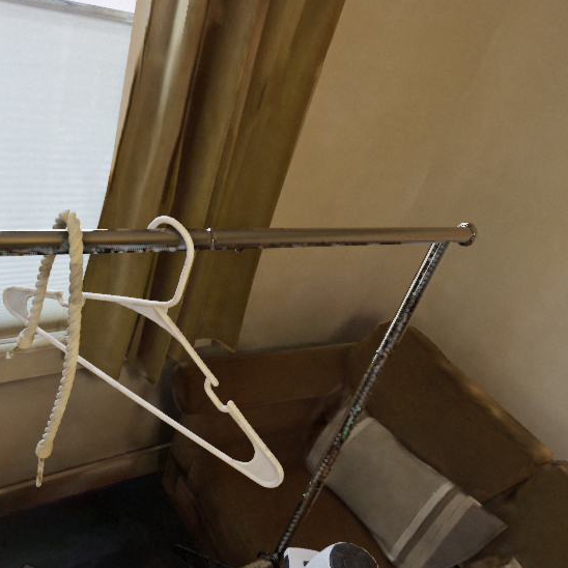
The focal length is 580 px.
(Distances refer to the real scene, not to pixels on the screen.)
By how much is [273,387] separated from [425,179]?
106.6cm

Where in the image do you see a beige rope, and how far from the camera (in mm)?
(73, 339), 518 mm

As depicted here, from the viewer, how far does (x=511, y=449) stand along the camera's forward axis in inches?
71.50

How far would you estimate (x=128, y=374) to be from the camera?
2.04 metres

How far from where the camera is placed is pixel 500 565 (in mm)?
1635

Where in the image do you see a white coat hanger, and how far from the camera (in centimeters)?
[264,475], 63.0 centimeters

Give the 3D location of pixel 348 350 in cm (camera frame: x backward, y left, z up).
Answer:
(-220.6, -23.6, -25.5)

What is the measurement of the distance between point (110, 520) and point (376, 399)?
38.74 inches

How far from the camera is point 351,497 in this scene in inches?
75.40

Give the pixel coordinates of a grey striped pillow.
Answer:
(413, 533)

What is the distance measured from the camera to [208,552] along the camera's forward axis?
1830 millimetres

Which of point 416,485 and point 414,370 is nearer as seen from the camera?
point 416,485

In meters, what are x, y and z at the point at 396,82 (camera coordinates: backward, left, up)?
(-2.009, -0.364, 0.663)

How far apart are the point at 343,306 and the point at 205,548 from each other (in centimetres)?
119.4

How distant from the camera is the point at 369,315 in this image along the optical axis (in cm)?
269.1

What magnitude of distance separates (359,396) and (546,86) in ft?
5.04

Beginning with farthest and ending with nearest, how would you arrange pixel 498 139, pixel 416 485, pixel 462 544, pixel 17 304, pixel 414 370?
pixel 498 139, pixel 414 370, pixel 416 485, pixel 462 544, pixel 17 304

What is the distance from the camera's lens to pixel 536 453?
71.52 inches

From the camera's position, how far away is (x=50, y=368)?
1.75 m

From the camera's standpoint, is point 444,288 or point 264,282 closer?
point 264,282
